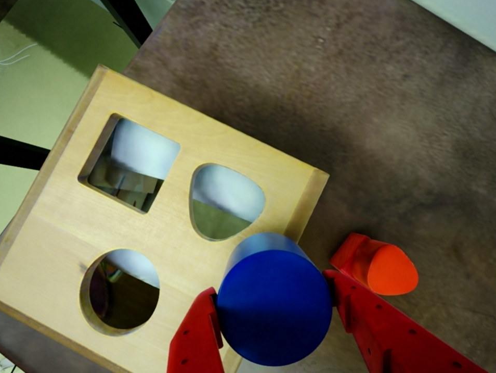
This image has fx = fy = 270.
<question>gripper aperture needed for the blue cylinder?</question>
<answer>Maybe 3.6 cm.</answer>
